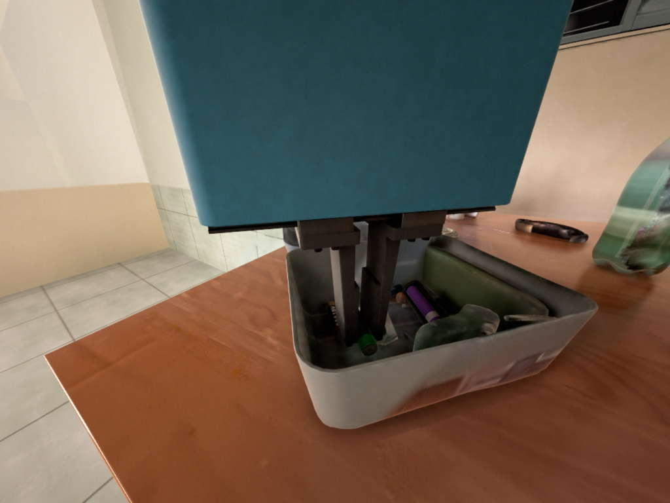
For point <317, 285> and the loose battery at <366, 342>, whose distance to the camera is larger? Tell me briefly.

Point <317, 285> is the farther one.

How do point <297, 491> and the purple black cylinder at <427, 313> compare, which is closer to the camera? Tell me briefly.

I'd say point <297, 491>.

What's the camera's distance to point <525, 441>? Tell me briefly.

Roughly 0.115 m.

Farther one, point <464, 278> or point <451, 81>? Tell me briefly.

Point <464, 278> is farther.

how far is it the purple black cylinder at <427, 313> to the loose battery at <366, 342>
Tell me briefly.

It comes to 0.081 m.

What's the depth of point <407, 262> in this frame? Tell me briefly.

Roughly 0.236 m from the viewpoint.

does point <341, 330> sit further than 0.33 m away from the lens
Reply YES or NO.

NO.

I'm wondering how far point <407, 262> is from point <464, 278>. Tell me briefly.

About 0.059 m.

